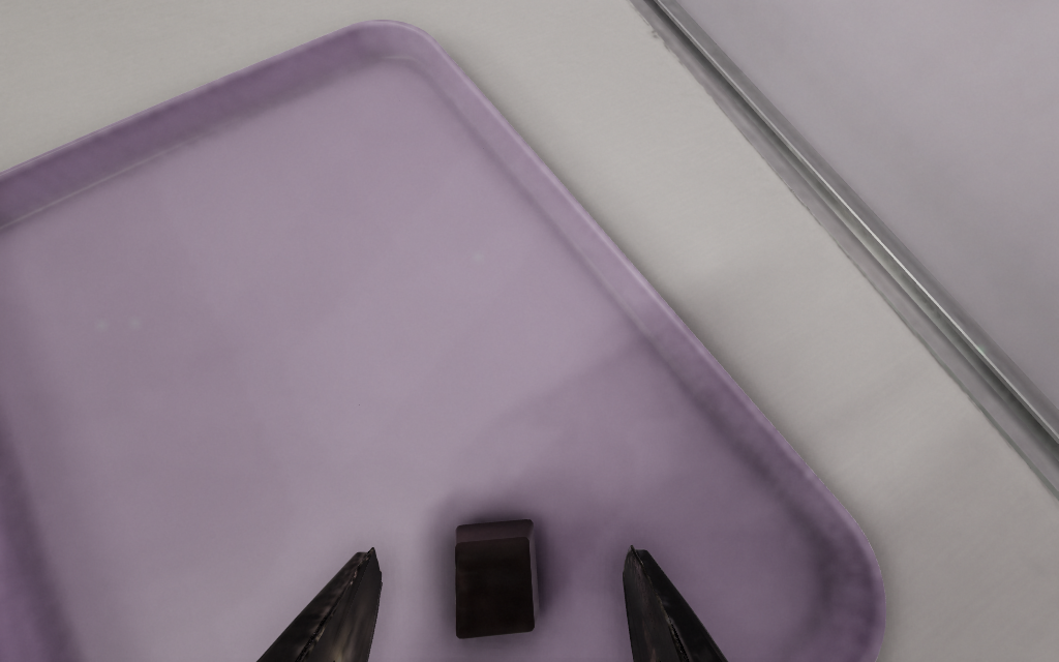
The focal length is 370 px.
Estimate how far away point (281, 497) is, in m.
0.12
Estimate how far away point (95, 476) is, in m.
0.12
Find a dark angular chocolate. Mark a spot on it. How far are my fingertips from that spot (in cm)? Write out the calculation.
Where the fingertips would meet: pixel (502, 568), depth ≈ 9.8 cm
Dark angular chocolate: pixel (507, 590), depth ≈ 10.4 cm
Ahead = object depth − fingertip depth = 10.4 − 9.8 = 0.6 cm
Right of the fingertips ≈ 0.1 cm
Down from the fingertips ≈ 1.0 cm
Total distance = √(ahead² + right² + down²) = √(0.6² + 0.1² + 1.0²) = 1.2 cm
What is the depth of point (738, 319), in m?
0.15
